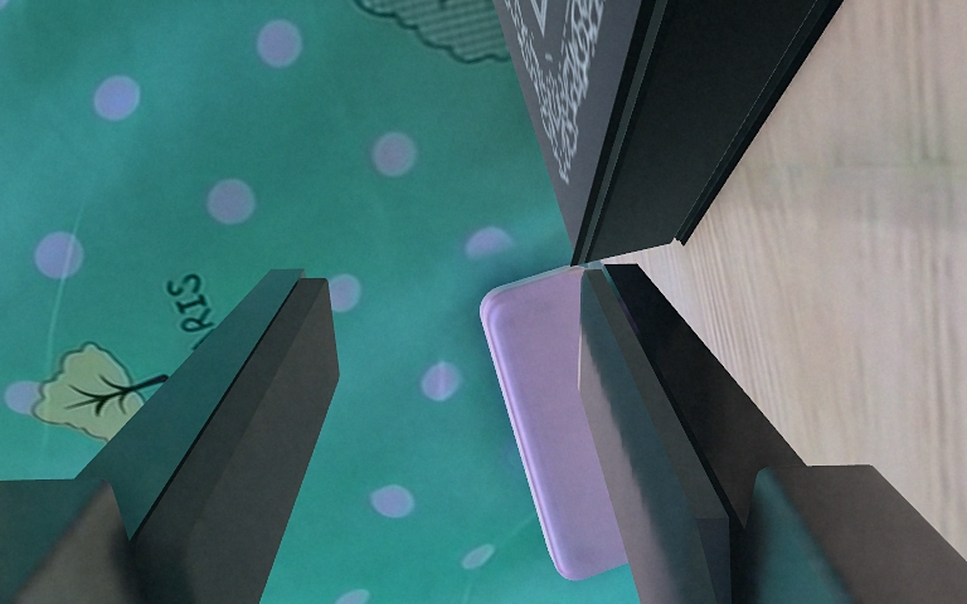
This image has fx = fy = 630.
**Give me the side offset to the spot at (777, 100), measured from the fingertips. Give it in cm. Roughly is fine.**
right: 9

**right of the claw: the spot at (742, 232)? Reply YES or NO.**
YES

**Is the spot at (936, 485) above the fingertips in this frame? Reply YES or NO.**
NO

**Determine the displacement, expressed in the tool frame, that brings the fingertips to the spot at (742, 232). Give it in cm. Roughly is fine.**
right: 10 / down: 4 / forward: 14

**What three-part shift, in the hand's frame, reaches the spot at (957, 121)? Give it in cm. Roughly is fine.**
right: 10 / up: 2 / forward: 6

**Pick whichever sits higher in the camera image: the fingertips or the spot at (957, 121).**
the spot at (957, 121)

